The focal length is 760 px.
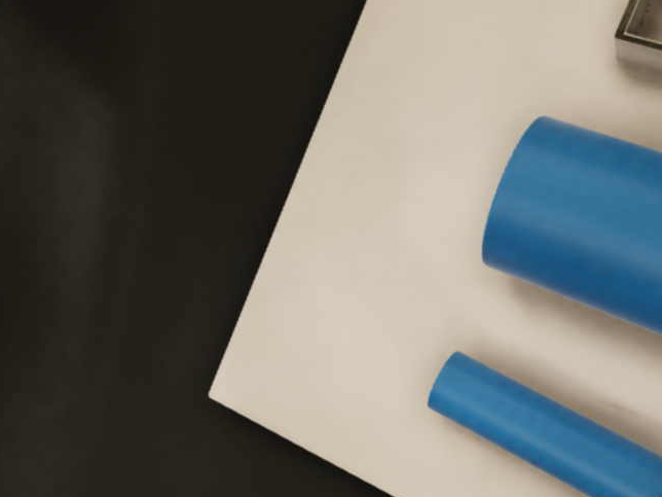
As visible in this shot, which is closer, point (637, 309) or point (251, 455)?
point (637, 309)

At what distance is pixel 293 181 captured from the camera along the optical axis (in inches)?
8.01

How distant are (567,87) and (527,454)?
8.2 centimetres

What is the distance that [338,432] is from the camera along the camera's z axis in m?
0.181

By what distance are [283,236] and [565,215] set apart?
3.10 inches

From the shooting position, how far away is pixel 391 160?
18.6 centimetres

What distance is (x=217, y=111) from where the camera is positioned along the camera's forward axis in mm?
215

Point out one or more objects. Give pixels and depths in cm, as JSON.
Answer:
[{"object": "thin blue cylinder", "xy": [639, 482], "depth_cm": 14.3}]

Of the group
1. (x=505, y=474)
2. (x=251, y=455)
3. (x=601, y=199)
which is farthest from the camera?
(x=251, y=455)

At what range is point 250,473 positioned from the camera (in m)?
0.197

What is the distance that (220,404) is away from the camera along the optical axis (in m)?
0.203

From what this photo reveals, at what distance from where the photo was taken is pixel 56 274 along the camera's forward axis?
0.752 ft

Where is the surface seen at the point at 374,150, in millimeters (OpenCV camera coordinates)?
(11, -24, 188)

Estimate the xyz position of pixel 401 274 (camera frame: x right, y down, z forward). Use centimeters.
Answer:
(1.7, 0.6, 18.1)

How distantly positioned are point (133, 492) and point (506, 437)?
11.1cm

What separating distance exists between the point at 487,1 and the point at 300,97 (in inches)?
2.12

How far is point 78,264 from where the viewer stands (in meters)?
0.226

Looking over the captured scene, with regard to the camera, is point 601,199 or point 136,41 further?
point 136,41
